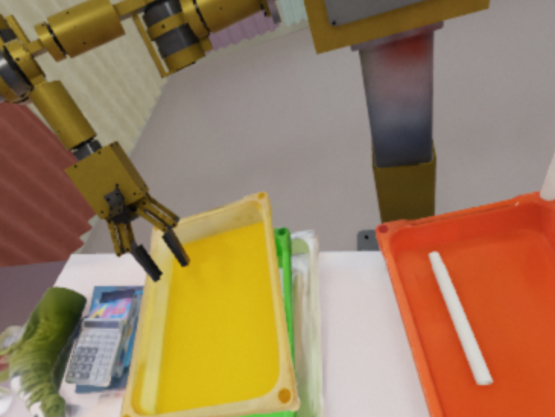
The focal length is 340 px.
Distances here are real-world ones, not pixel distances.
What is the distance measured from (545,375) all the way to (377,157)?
1.903 ft

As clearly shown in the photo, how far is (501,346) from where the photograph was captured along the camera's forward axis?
58.4cm

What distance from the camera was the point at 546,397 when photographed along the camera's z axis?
52.9 cm

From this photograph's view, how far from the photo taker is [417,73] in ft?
2.491

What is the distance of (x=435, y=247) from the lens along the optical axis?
28.41 inches

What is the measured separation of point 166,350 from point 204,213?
1.016ft

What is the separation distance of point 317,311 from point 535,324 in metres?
0.362

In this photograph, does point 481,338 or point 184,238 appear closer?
point 481,338

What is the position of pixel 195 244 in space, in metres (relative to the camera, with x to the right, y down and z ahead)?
(-0.216, 0.093, 0.852)

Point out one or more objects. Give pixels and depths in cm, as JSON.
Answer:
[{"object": "yellow tray", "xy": [187, 326], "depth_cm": 70.7}, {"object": "green curved decoration", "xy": [31, 356], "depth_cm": 83.5}, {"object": "white tube", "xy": [466, 338], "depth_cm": 58.3}]

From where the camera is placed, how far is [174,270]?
0.817 metres

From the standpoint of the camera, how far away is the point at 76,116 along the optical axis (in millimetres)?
472

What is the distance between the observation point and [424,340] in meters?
0.620

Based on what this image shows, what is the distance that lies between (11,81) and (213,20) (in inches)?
16.13

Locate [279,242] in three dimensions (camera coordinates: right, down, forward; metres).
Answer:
(-0.003, 0.082, 0.804)

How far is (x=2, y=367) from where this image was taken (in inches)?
34.46

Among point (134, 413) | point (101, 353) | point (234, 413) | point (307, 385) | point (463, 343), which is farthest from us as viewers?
point (101, 353)

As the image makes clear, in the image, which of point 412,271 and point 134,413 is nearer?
point 134,413
